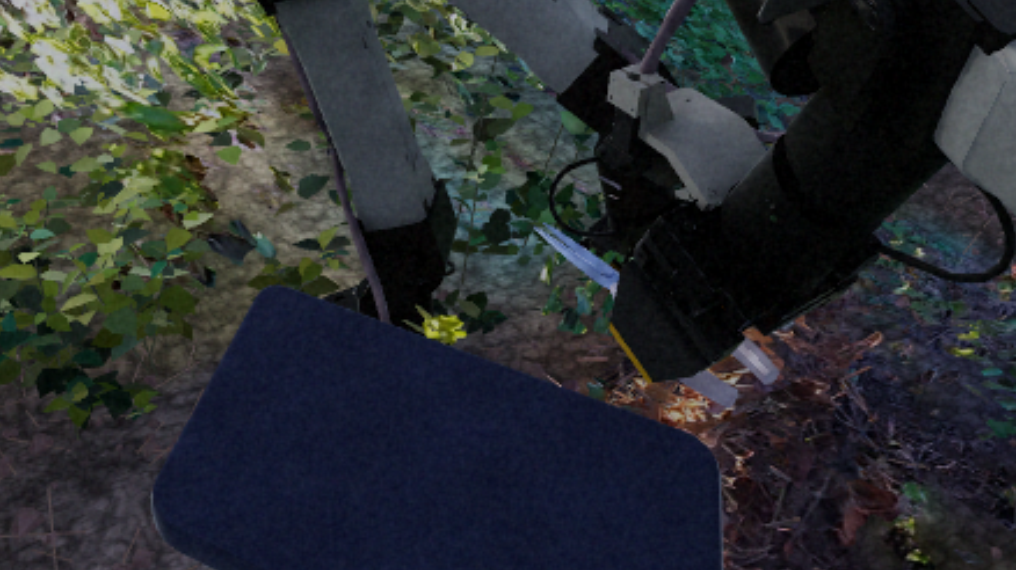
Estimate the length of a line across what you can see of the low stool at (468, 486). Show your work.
True span ≈ 26.7 cm
Edges: (153, 486), (720, 486)
Span in pixels = 720 − 153 = 567 px
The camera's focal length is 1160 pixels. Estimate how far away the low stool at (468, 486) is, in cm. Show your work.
Depth = focal length × true span ÷ span in pixels = 1160 × 26.7 ÷ 567 = 54.6 cm
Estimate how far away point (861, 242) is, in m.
0.49
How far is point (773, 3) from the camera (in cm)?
43.8
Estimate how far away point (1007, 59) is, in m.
0.35
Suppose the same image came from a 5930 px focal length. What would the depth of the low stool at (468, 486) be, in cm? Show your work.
Depth = focal length × true span ÷ span in pixels = 5930 × 26.7 ÷ 567 = 279.2 cm
